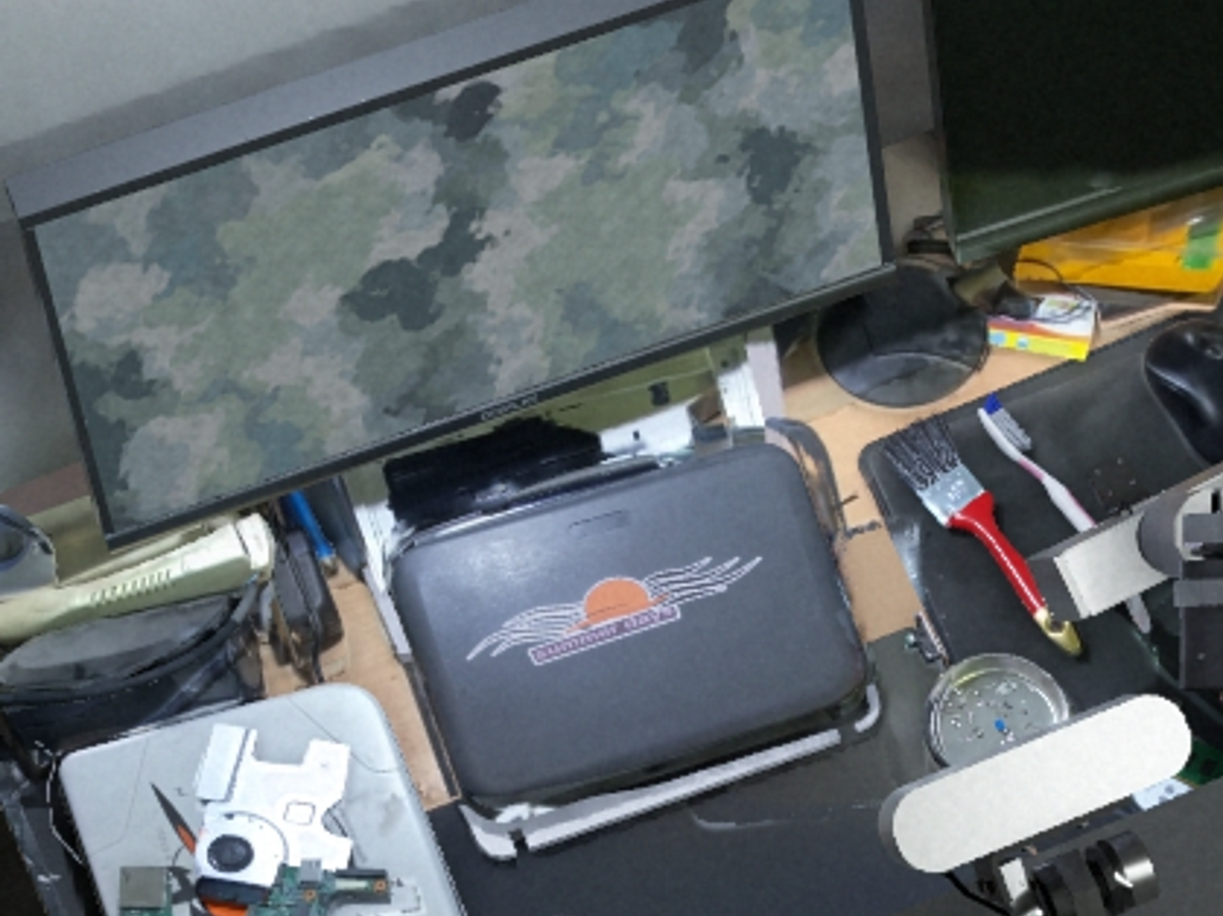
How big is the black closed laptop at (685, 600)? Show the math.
Real size ≈ 26.8 cm
Opposite edges: (423, 688), (831, 552)
Apparent size = √((831 - 423)² + (688 - 552)²) = 430 px
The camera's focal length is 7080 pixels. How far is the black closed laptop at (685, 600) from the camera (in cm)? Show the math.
Depth = focal length × real size / apparent size = 7080 × 26.8 / 430 = 441.3 cm
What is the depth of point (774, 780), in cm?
439.0
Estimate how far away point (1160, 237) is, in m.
4.55
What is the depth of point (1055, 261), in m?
4.54
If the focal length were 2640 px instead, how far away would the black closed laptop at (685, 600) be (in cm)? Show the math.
Depth = focal length × real size / apparent size = 2640 × 26.8 / 430 = 164.5 cm
